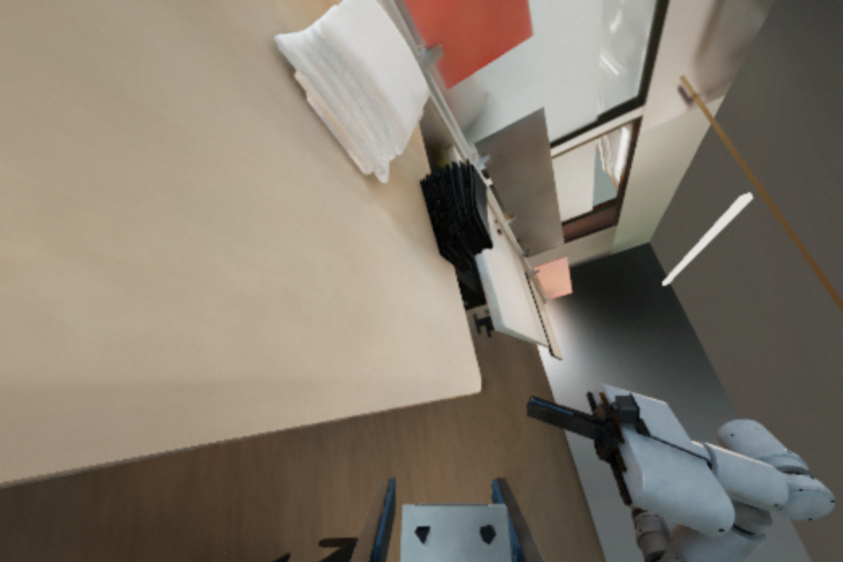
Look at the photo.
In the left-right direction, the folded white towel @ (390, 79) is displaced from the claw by 0.061 m left.
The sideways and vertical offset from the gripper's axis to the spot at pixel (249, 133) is 0.161 m left and 0.257 m up.
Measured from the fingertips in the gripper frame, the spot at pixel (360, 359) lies 0.076 m left, 0.062 m up and 0.107 m forward.
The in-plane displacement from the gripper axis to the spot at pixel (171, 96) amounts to 0.180 m left and 0.251 m up.
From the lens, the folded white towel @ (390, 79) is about 0.378 m away.
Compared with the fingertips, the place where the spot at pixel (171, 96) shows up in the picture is higher.
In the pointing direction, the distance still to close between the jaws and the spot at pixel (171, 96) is 0.007 m.
